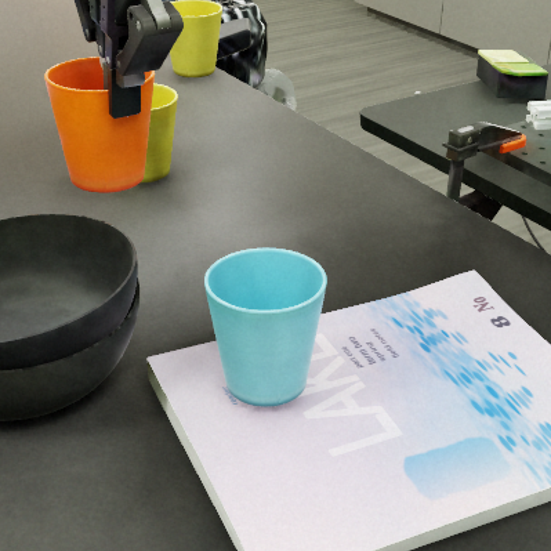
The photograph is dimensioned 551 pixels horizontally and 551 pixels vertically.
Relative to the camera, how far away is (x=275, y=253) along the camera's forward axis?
632mm

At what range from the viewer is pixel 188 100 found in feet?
3.768

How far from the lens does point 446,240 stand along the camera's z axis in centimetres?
86.2

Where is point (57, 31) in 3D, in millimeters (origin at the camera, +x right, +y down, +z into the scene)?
(-322, -360, 1375)

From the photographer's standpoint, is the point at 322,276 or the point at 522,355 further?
the point at 522,355

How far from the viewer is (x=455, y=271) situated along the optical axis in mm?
817

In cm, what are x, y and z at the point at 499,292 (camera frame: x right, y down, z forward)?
(18.7, 1.4, 79.0)

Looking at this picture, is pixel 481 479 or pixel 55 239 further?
pixel 55 239

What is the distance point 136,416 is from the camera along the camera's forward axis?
25.50 inches

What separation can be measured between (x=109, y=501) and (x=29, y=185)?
0.454 m

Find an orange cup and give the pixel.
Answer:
(105, 142)

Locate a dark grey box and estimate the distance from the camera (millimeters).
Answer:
(529, 83), 1104 millimeters

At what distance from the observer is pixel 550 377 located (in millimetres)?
661

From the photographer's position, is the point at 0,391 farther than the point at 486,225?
No

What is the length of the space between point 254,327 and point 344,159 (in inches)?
18.47

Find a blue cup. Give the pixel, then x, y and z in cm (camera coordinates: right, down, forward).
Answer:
(278, 312), at (0.2, 2.2, 56.8)

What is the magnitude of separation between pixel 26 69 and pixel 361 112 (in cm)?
46.3

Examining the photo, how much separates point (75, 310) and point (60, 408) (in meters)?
0.095

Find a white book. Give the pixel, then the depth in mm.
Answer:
(370,459), 591 mm

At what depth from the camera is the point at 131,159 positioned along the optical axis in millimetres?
681

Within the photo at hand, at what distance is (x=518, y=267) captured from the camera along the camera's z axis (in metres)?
0.824
